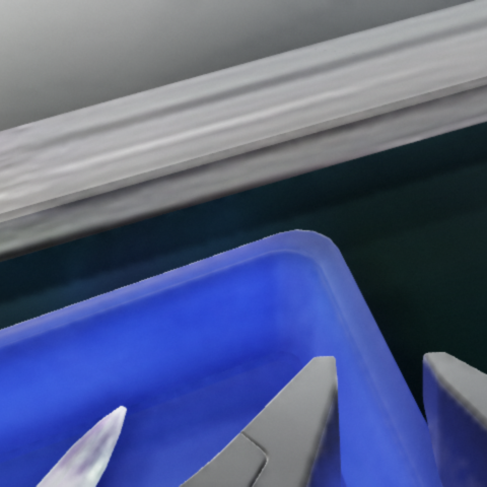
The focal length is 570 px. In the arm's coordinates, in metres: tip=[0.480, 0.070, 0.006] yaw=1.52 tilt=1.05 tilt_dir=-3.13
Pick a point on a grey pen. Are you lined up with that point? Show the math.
Grey pen: pixel (73, 474)
Going straight down, the gripper lands at: (385, 431)
Offset right in the picture ≈ -0.078 m
Offset up in the picture ≈ 0.002 m
Picture right, in the arm's axes = (cos(yaw), sin(yaw)) = (cos(1.52), sin(1.52)) = (0.051, 0.999)
Picture up, in the arm's axes = (-sin(yaw), cos(yaw)) = (-0.999, 0.051)
Move = offset right · picture right + offset up · picture up = -0.078 · (0.051, 0.999) + 0.002 · (-0.999, 0.051) = (-0.006, -0.078) m
New position = tip + move = (0.480, 0.070) + (-0.006, -0.078) = (0.474, -0.008) m
Length of the move = √((-0.006)² + (-0.078)²) = 0.078 m
Lined up (within 0.02 m)? 0.078 ≥ 0.02, so no
